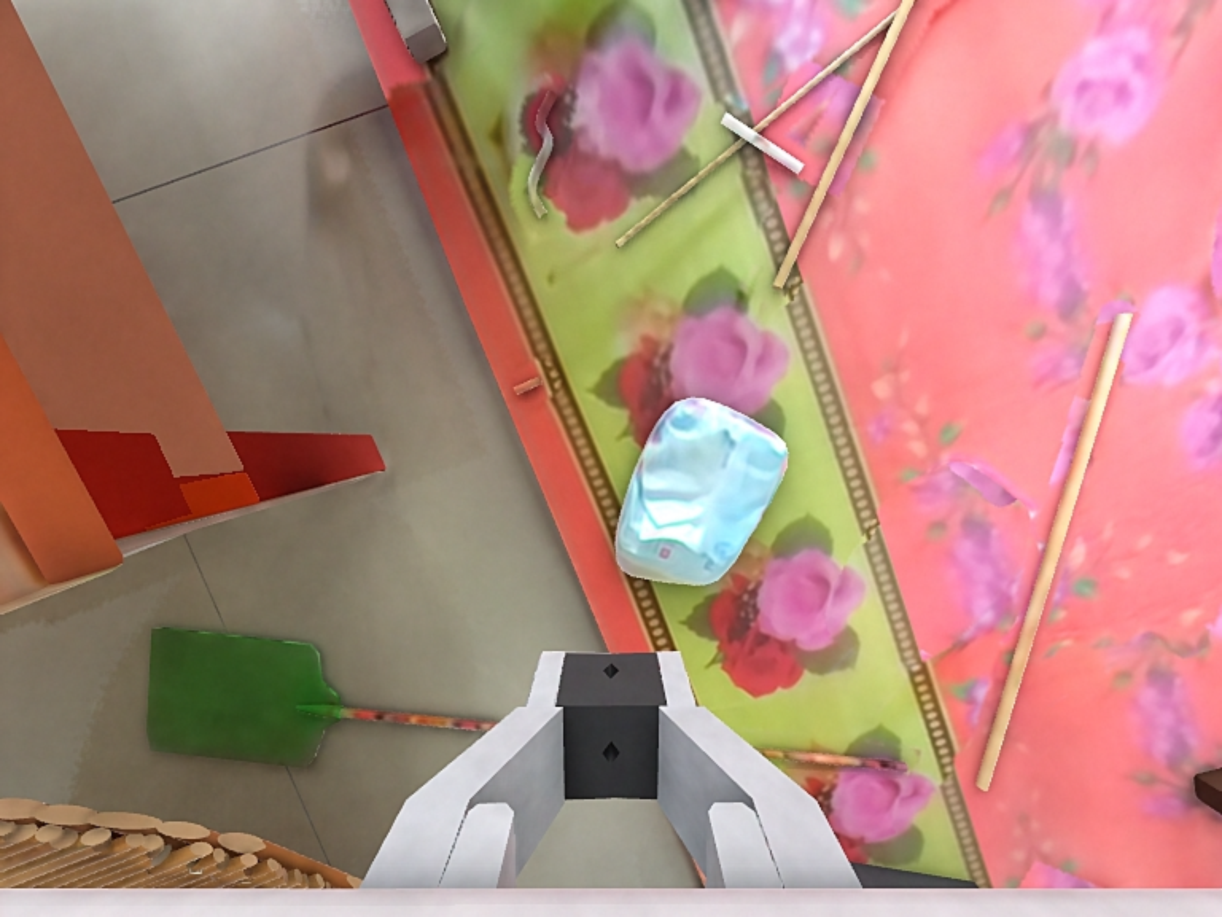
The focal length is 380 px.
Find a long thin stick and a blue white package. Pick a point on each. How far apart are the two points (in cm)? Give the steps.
Long thin stick: pixel (837, 150), depth ~ 30.8 cm
Blue white package: pixel (713, 473), depth ~ 30.7 cm
Offset in the image plane ~ 28.1 cm
Depth offset = 30.8 - 30.7 = 0.1 cm
Straight-line distance = sqrt(offset in the image plane**2 + depth offset**2) = sqrt(28.1**2 + 0.1**2) = 28.1 cm
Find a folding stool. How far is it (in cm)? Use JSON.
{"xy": [417, 23], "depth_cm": 28.5}
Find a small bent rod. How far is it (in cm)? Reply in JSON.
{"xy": [541, 113], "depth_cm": 30.9}
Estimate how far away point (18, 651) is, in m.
0.37
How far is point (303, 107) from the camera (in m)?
0.31
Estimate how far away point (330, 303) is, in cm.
33.1
